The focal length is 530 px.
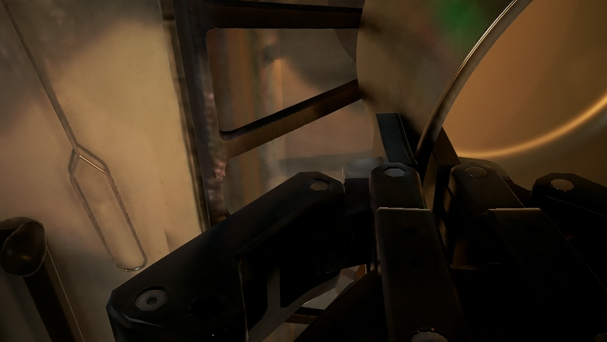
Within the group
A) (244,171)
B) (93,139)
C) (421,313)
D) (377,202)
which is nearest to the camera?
(421,313)

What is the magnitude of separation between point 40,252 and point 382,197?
26.4 cm

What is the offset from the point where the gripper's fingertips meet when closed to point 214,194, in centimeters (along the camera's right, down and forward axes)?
(-8.0, 2.2, 12.0)

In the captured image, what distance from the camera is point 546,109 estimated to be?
0.884 feet

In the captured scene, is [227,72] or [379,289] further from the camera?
[227,72]

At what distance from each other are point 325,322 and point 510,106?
211mm

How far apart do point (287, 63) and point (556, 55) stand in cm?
15.0

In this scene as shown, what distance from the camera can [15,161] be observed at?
0.303 meters

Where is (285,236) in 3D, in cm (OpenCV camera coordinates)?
(-0.4, 1.3, 10.9)

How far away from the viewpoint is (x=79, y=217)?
33.2 centimetres

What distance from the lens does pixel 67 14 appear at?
0.854 feet

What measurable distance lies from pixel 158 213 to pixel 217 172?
0.290ft

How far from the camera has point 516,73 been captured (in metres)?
0.252

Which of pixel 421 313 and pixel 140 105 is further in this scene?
pixel 140 105

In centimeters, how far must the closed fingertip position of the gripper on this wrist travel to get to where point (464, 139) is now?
11.3

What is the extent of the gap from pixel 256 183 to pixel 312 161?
4.2 cm

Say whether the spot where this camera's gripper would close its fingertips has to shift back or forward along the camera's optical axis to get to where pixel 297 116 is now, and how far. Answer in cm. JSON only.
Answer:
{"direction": "forward", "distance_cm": 8.8}

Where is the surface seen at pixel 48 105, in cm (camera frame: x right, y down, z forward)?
(-13.8, -3.5, 28.7)

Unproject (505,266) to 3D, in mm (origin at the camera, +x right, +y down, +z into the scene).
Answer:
(36, 17, 95)

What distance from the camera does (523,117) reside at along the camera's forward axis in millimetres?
270

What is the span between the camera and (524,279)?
0.087 metres

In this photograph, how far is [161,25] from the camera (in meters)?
0.270

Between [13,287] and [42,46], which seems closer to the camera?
[42,46]

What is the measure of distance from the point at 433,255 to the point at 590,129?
8.93 inches

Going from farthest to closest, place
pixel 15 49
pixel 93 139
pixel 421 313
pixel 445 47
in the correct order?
pixel 93 139
pixel 15 49
pixel 445 47
pixel 421 313

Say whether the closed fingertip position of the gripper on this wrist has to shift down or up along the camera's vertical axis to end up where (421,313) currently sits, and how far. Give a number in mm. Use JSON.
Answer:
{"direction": "down", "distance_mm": 31}

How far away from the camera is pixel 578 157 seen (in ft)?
0.891
